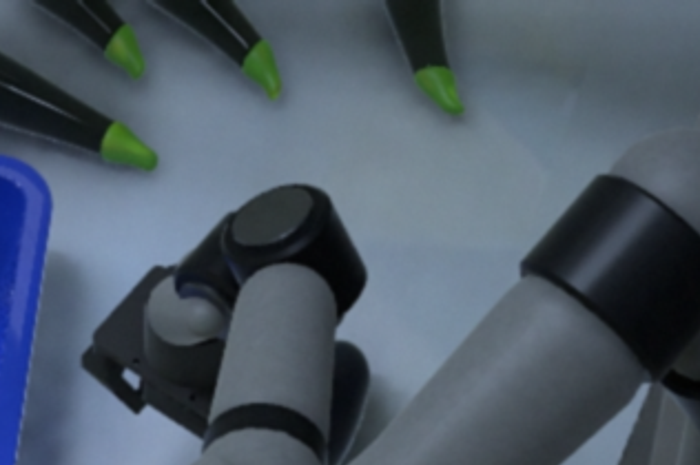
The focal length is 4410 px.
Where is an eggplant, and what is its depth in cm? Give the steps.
Position in the image: (16, 102)
Endpoints: (23, 130), (48, 80)
Span in pixels = √((48 − 23)² + (130 − 80)²) = 56 px
True span ≈ 3.5 cm
Distance = focal length × true span / span in pixels = 4410 × 3.5 / 56 = 275.6 cm
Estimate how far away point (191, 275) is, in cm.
238.5
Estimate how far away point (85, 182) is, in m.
2.789
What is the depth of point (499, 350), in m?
2.084
